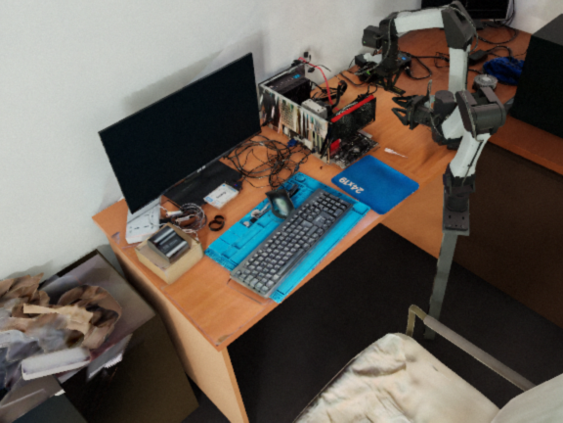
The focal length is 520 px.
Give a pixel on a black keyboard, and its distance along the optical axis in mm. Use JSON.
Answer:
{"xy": [304, 228], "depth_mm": 1587}

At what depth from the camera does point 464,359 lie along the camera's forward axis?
2.060 metres

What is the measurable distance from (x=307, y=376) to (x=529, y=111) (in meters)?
1.313

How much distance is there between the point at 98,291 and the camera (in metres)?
1.659

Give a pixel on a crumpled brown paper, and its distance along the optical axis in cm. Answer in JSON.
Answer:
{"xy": [103, 313], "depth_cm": 156.3}

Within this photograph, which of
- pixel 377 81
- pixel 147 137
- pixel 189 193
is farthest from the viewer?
pixel 377 81

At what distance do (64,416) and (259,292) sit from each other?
784 millimetres

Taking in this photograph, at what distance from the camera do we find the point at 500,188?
6.468 feet

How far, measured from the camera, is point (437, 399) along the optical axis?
4.950 ft

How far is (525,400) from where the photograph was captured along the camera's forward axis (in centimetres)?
125.7

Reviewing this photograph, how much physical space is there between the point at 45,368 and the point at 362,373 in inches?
35.15

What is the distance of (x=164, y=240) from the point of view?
1507 mm

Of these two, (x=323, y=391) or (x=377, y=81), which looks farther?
(x=377, y=81)

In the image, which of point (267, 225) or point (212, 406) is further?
point (212, 406)

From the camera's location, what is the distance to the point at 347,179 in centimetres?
176.0

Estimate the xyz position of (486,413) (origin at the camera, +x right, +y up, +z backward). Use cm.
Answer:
(58.2, -57.4, -145.7)

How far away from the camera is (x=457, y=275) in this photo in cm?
235.3

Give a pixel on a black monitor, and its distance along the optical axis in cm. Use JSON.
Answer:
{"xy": [174, 124], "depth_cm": 156.2}

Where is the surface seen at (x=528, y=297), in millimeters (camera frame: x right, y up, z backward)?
(1050, -364, -2171)

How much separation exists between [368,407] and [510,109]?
3.955 ft
